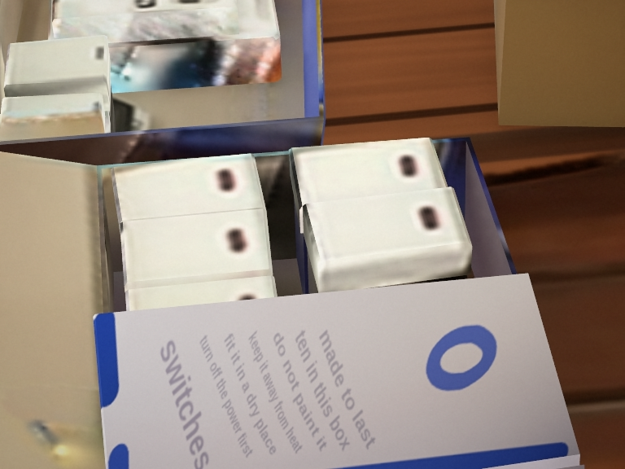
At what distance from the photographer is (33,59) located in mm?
492

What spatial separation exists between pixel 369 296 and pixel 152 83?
224 mm

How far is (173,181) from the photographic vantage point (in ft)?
1.430

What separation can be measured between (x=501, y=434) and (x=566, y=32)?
0.603ft

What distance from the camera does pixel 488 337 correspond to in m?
0.335

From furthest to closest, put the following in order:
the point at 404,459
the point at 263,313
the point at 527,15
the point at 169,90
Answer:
the point at 169,90 → the point at 527,15 → the point at 404,459 → the point at 263,313

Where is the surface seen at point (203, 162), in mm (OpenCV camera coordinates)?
(-29, -19, 442)

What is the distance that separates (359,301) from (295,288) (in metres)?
0.134

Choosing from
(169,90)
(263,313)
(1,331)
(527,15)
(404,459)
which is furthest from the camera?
(169,90)

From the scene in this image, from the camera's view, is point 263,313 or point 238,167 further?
point 238,167

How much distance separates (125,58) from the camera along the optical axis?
0.526 meters

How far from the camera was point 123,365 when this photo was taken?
1.072ft

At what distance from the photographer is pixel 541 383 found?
342 millimetres

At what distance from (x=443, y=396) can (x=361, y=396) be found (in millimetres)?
17

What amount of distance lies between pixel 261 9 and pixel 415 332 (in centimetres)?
23.0

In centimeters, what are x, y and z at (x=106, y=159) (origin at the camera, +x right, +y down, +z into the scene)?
(-5.7, -2.1, 45.7)

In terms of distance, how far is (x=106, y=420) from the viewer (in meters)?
0.332

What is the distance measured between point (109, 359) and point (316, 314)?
4.2 cm

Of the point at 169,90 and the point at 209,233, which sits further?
the point at 169,90

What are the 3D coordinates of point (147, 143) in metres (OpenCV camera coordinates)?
(-0.045, -0.025, 0.455)

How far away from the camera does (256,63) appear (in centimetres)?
53.1

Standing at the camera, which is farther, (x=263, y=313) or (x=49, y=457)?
(x=49, y=457)

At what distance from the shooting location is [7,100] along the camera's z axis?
479 millimetres
